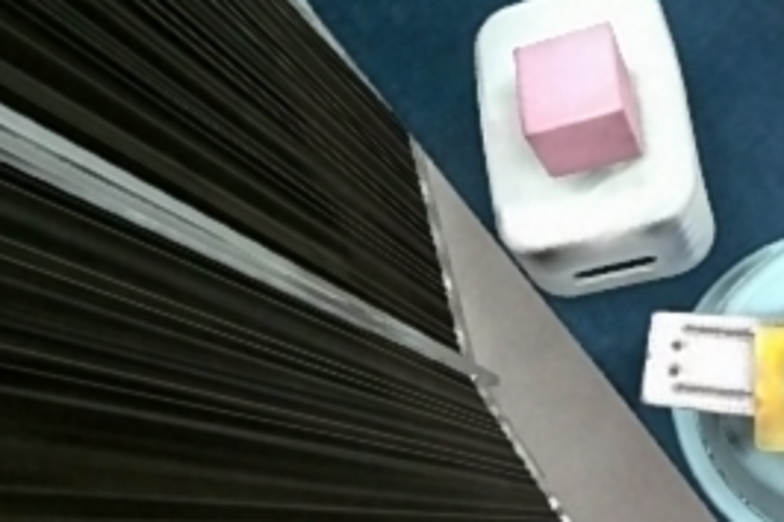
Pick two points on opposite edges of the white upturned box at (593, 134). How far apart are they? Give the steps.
Real size ≈ 15.5 cm
Edge pixels: (486, 158), (689, 114)
Size in the image = √((689 - 486)² + (158 - 114)²) = 208 px
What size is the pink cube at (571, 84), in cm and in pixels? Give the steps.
Real size ≈ 9.4 cm
Edge pixels: (560, 35), (591, 167)
Size in the image = √((591 - 560)² + (167 - 35)²) = 136 px
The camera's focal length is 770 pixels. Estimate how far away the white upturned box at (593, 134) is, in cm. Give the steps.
Depth = focal length · real size / size in the image = 770 · 15.5 / 208 = 57.4 cm
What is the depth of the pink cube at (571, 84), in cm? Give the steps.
Depth = focal length · real size / size in the image = 770 · 9.4 / 136 = 53.2 cm
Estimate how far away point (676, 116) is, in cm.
55.4
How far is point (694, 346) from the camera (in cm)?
48.6
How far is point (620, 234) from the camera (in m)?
0.551
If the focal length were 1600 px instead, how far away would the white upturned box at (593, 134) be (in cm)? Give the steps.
Depth = focal length · real size / size in the image = 1600 · 15.5 / 208 = 119.2 cm
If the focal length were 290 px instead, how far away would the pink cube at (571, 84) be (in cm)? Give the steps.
Depth = focal length · real size / size in the image = 290 · 9.4 / 136 = 20.0 cm
